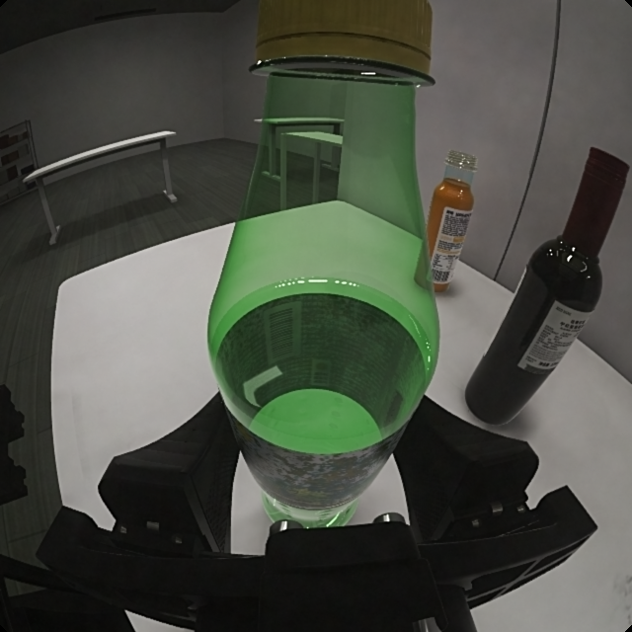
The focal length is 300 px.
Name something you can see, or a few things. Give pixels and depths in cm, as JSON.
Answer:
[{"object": "green soda bottle", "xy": [312, 359], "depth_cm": 5.1}, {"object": "dark wine bottle", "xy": [554, 304], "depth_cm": 15.3}, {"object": "orange juice bottle", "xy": [440, 227], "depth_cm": 33.4}]

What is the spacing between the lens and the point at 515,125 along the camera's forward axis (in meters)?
0.29

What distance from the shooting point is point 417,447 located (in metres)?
0.09

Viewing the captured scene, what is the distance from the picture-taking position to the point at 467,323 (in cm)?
34.4

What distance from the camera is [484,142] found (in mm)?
346

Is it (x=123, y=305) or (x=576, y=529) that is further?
(x=123, y=305)

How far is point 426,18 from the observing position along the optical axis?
0.03m

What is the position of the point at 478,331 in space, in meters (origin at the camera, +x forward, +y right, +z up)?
(0.334, 0.197, -0.019)

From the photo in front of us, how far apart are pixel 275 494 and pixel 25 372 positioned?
70.93 inches

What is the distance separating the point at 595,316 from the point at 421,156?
37.5cm

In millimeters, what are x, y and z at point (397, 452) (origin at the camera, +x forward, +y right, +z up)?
(107, 32, -53)

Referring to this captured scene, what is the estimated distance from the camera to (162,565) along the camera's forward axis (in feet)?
0.12

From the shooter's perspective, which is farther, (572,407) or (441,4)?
(441,4)

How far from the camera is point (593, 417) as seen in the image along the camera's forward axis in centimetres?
22.8

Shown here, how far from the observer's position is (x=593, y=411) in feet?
0.77

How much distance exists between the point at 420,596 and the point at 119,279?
1.585 feet

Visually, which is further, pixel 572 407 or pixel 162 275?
pixel 162 275

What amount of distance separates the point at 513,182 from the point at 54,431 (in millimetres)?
618
